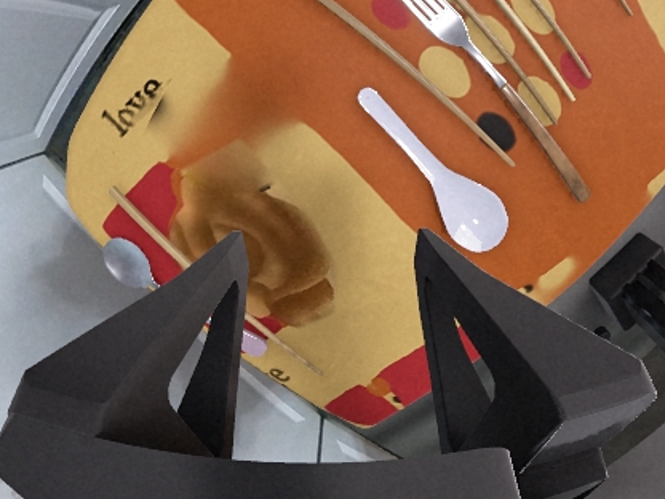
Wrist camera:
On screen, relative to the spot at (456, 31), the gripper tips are lower.
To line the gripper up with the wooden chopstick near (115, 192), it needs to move 0.17 meters to the left.
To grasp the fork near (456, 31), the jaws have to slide right.
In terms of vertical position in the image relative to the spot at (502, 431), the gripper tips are further up.
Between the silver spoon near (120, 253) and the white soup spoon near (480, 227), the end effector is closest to the white soup spoon.
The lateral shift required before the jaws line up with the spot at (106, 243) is 0.19 meters to the left.
